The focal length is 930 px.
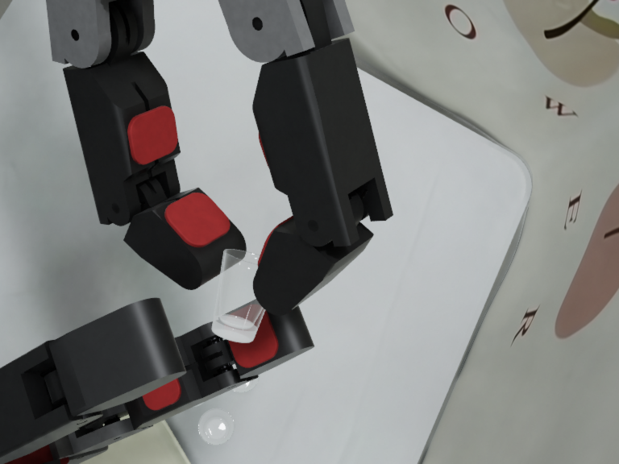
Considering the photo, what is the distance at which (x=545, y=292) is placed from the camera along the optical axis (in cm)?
80.6

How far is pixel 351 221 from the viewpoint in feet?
1.403

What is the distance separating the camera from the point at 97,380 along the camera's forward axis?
0.439 meters

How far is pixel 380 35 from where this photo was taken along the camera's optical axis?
965mm

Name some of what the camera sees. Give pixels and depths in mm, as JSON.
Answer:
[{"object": "clear shot glass", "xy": [214, 424], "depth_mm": 880}]

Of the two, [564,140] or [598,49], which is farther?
[564,140]

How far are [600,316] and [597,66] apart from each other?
0.695 ft

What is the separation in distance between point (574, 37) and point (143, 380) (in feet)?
1.585

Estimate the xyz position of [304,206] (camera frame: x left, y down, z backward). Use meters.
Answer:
(0.002, -0.012, -0.433)

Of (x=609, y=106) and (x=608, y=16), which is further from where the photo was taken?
(x=609, y=106)

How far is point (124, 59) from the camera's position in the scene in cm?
50.0

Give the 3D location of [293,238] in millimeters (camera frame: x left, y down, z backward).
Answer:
(8, 3, -447)

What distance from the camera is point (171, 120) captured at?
20.13 inches

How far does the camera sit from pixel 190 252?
0.493 meters

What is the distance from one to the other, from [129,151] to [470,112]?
1.849ft

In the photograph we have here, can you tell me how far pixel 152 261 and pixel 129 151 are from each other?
0.063 metres

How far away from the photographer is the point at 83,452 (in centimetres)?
61.7

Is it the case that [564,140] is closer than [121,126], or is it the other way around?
[121,126]
